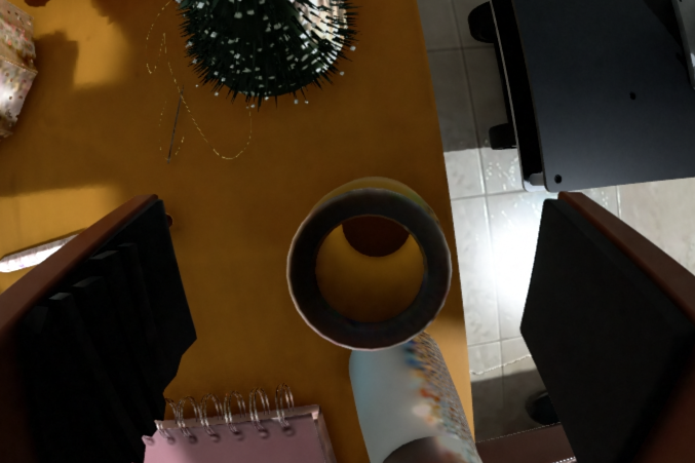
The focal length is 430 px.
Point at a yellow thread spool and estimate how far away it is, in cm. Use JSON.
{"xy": [381, 296], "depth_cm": 12.0}
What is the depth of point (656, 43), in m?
0.530
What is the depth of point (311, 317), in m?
0.082
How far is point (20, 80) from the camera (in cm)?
15.7
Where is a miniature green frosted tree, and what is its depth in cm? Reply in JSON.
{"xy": [273, 22], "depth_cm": 9.2}
